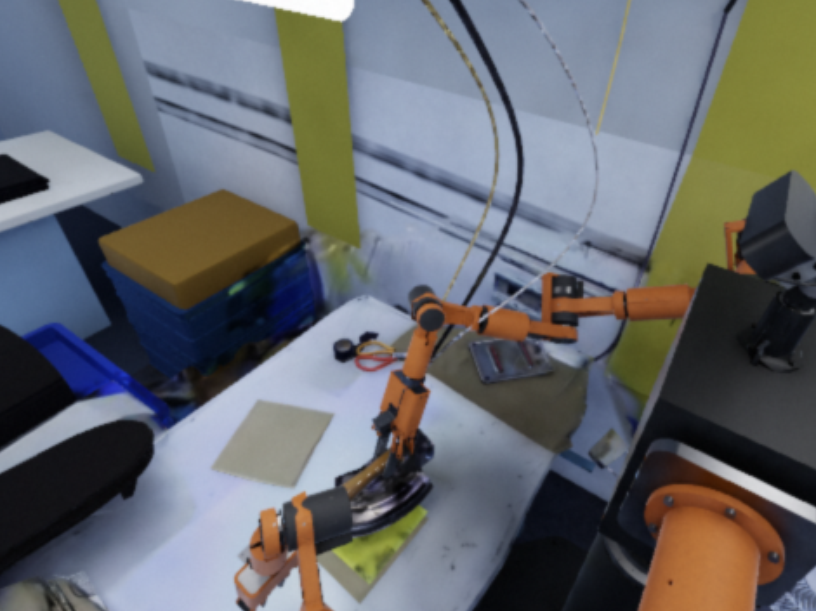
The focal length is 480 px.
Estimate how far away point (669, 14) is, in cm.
101.2
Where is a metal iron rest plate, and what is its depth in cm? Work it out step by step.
Position in the image: (493, 354)
Edge pixels: (474, 364), (546, 352)
Apparent span = √((546 - 474)² + (364 - 352)²) = 73 px
Actual span ≈ 21.9 cm
Distance = focal length × actual span / apparent span = 480 × 21.9 / 73 = 144.0 cm
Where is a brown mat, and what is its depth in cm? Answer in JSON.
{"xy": [528, 408], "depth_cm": 123.4}
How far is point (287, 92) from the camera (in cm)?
171.9
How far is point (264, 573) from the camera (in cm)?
59.9
